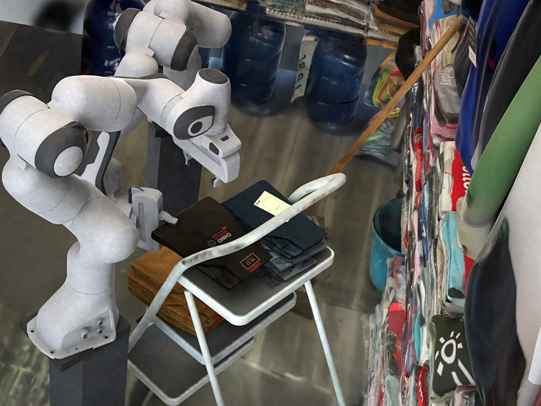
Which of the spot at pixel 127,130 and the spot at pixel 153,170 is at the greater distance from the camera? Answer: spot at pixel 153,170
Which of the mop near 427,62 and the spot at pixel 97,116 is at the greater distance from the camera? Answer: mop near 427,62
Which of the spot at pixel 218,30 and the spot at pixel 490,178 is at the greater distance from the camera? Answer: spot at pixel 218,30
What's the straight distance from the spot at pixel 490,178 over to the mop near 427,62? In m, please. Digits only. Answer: 1.12
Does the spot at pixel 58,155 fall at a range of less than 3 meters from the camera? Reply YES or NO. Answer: YES
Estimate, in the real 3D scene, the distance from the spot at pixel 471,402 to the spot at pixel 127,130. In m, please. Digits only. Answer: 1.09
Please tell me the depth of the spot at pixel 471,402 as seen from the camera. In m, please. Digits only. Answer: 2.06
